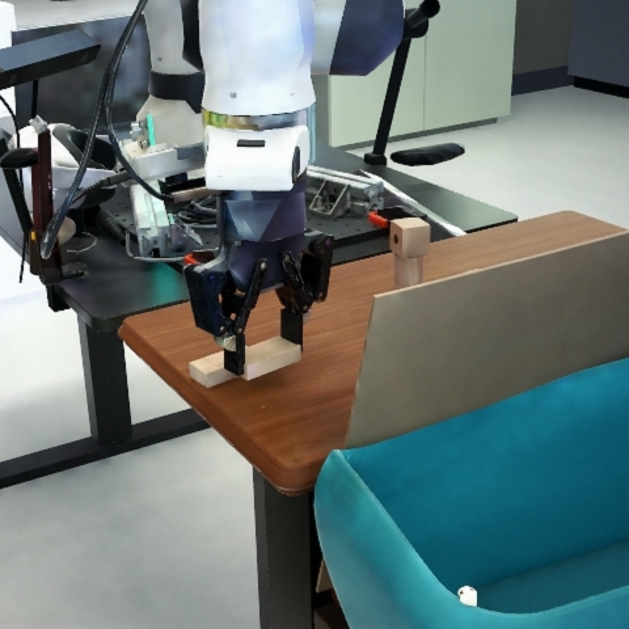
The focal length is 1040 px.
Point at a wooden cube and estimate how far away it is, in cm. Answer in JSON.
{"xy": [409, 240], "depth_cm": 99.1}
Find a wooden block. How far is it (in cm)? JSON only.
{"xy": [278, 355], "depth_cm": 88.9}
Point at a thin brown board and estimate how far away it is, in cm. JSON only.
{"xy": [469, 315], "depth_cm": 72.5}
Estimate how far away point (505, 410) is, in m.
0.807
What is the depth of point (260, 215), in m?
0.815
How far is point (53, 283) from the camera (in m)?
1.243
